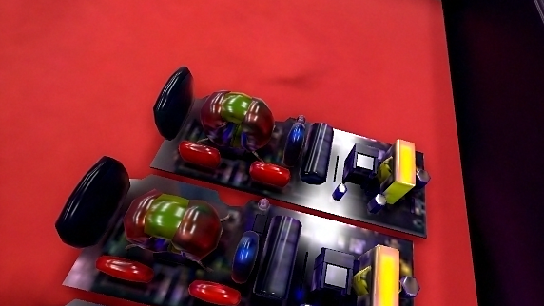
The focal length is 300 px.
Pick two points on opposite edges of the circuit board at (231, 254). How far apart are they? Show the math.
Real size ~ 16.7 cm
Edge pixels: (60, 214), (413, 298)
Size in pixels = sqrt((413 - 60)**2 + (298 - 214)**2) = 363 px
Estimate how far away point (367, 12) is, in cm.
31.1
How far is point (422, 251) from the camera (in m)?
0.18
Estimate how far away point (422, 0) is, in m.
0.34
